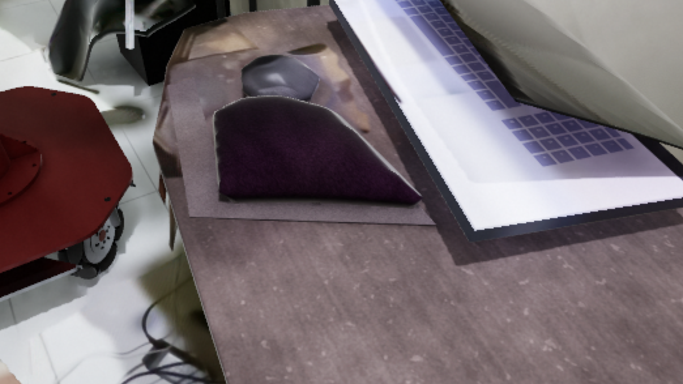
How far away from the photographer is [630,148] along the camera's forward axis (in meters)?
0.605

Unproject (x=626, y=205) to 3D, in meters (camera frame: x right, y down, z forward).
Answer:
(0.266, 0.014, 0.542)

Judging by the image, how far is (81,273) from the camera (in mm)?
1128

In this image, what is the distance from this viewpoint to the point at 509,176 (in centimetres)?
55.3

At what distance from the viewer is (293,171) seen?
579mm

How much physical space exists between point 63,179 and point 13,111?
290 mm

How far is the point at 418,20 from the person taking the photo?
0.765 m

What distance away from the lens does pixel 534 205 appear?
0.527 m

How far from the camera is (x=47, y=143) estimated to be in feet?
3.929

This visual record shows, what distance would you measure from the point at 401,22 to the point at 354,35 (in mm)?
69

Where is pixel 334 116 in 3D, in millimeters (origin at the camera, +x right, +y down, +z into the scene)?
(-8, -87, 656)

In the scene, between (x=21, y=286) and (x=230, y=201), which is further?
(x=21, y=286)

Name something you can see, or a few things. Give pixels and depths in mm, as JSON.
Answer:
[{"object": "dark purple cloth", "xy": [250, 160], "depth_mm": 584}, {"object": "laptop", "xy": [476, 90], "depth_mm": 657}]

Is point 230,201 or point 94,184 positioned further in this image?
point 94,184

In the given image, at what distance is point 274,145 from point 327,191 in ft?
0.257

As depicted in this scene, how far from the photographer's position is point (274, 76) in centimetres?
70.6

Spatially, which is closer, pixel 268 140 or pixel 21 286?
pixel 268 140

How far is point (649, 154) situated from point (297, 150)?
0.364 meters
